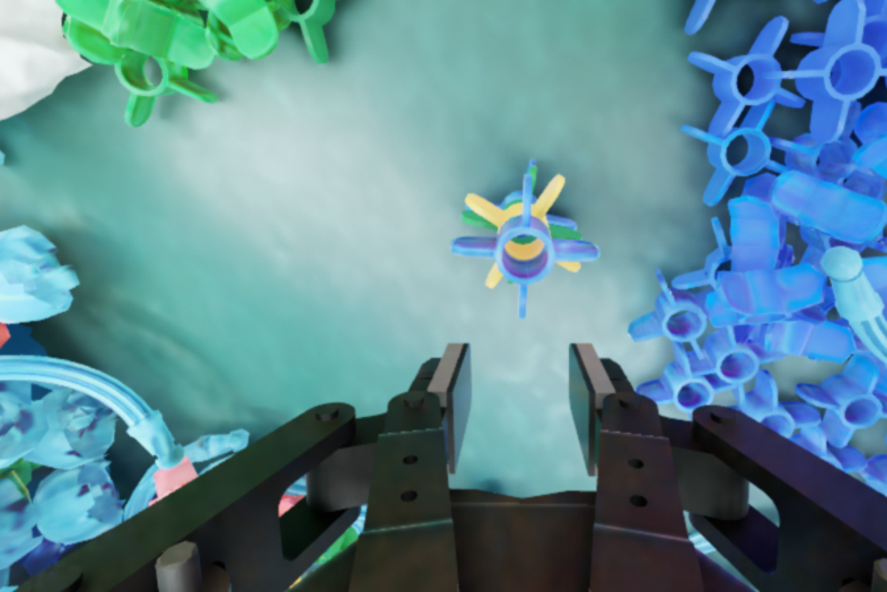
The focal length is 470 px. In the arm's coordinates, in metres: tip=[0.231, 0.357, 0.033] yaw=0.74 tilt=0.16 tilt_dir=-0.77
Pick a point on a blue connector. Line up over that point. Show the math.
Blue connector: pixel (726, 76)
Going straight down, the gripper lands at: (515, 259)
Error right in the image ≈ 0.096 m
Error up in the image ≈ 0.090 m
Image right, in the arm's axes = (cos(yaw), sin(yaw)) = (cos(0.74), sin(0.74)) = (0.738, 0.674)
Image up, in the arm's axes = (-sin(yaw), cos(yaw)) = (-0.674, 0.738)
Move = error right × image right + error up × image up = 0.096 × (0.738, 0.674) + 0.090 × (-0.674, 0.738) = (0.010, 0.131) m
Target = tip + move = (0.231, 0.357) + (0.010, 0.131) = (0.241, 0.488) m
Distance to move = √(0.010² + 0.131²) = 0.131 m
Lined up before moving (within 0.02 m)? 0.131 ≥ 0.02, so no
